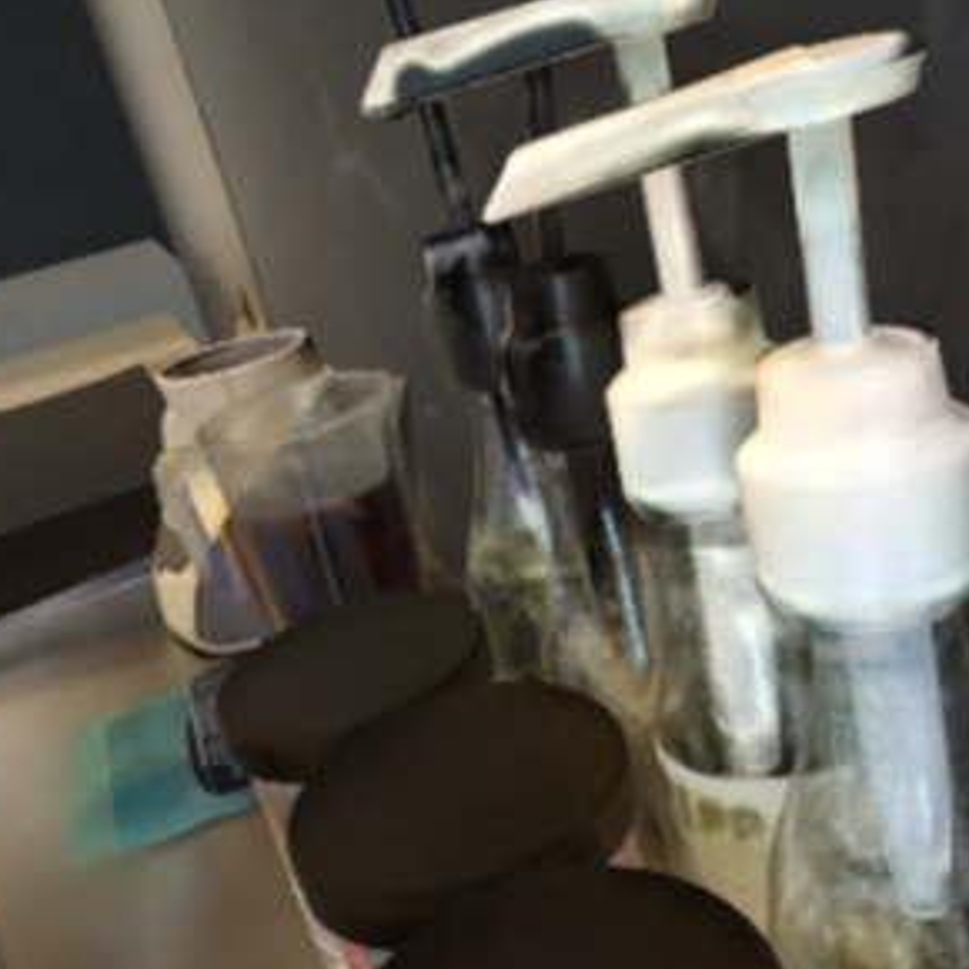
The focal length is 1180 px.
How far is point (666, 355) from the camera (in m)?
0.261
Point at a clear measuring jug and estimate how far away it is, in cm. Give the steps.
Position in the image: (355, 532)
Edge pixels: (177, 535), (417, 470)
Apparent span = √((417 − 177)² + (535 − 470)²) = 249 px
True span ≈ 15.4 cm
Distance from the camera = focal length × true span / apparent span = 1180 × 15.4 / 249 = 73.0 cm
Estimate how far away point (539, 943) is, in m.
0.249
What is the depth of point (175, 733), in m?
0.751
